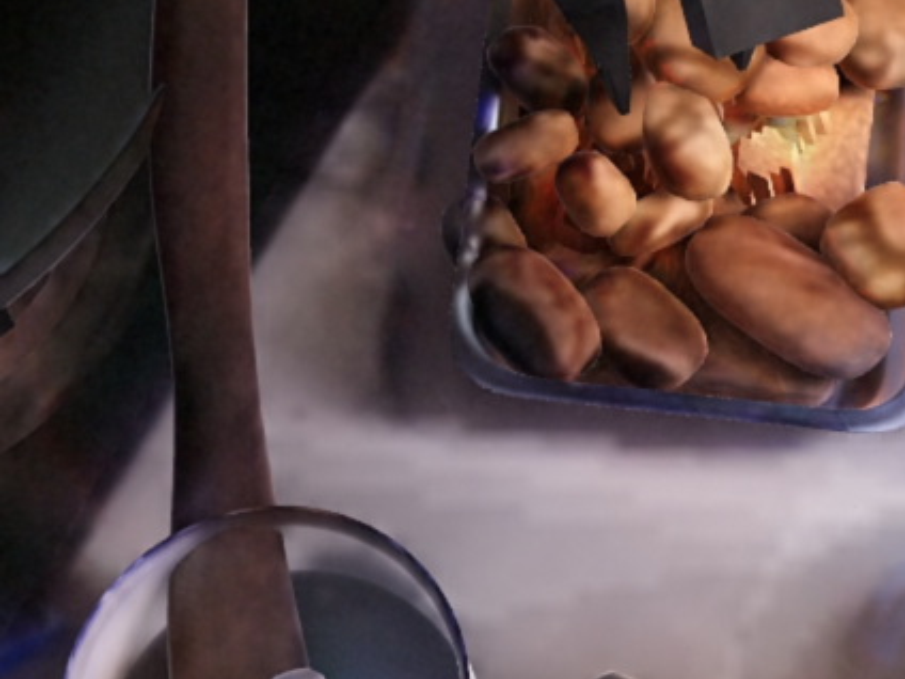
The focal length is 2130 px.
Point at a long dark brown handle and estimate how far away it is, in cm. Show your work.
Position in the image: (218, 182)
Opposite edges: (154, 218), (249, 213)
Size in the image = √((249 − 154)² + (218 − 213)²) = 95 px
Real size ≈ 3.1 cm
Depth = focal length × real size / size in the image = 2130 × 3.1 / 95 = 69.5 cm
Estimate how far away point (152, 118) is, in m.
0.679
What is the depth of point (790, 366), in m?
0.778
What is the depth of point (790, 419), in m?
0.755
